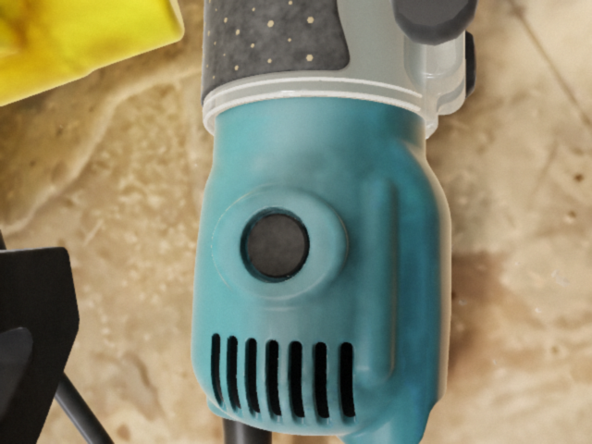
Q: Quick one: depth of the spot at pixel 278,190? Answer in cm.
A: 12.5
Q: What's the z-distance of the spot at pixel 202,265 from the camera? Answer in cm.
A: 14.0
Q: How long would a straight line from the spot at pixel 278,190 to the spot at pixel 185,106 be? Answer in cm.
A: 11.2
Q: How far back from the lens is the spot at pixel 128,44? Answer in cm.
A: 18.3
